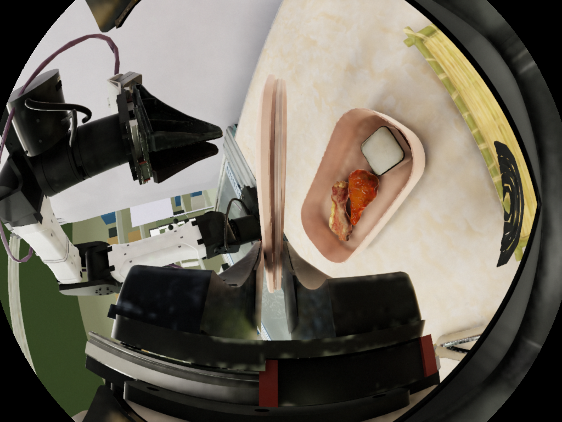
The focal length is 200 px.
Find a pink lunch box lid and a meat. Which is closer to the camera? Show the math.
Pink lunch box lid: at (269, 121), depth: about 7.3 cm
Meat: at (338, 198), depth: about 25.4 cm
Compare the depths: 7.3 < 25.4
Closer to the camera: pink lunch box lid
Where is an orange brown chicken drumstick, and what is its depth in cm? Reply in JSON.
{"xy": [359, 192], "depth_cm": 22.0}
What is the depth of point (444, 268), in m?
0.17
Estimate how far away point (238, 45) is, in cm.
35.4
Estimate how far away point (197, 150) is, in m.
0.21
